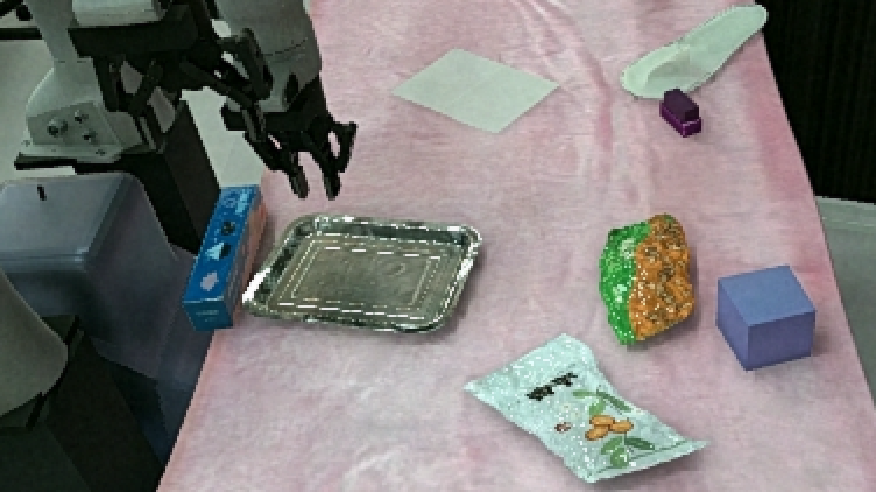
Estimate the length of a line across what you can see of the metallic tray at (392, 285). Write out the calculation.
Physical size ≈ 25.7 cm
Edge pixels: (263, 263), (465, 281)
Size in the image = √((465 − 263)² + (281 − 263)²) = 203 px
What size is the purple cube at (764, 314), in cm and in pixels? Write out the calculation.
Physical size ≈ 10.3 cm
Edge pixels: (756, 270), (775, 366)
Size in the image = √((775 − 756)² + (366 − 270)²) = 98 px
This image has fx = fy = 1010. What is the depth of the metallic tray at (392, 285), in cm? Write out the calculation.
Distance = focal length × physical size ÷ size in the image = 1010 × 25.7 ÷ 203 = 127.9 cm
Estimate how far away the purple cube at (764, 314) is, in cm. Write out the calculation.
Distance = focal length × physical size ÷ size in the image = 1010 × 10.3 ÷ 98 = 106.2 cm
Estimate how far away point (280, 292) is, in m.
1.218
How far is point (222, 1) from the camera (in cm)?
102.6
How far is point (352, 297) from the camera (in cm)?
120.1
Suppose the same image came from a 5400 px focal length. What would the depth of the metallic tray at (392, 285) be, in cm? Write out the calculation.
Distance = focal length × physical size ÷ size in the image = 5400 × 25.7 ÷ 203 = 683.6 cm
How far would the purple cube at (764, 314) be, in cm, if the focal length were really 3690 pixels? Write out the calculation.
Distance = focal length × physical size ÷ size in the image = 3690 × 10.3 ÷ 98 = 387.8 cm
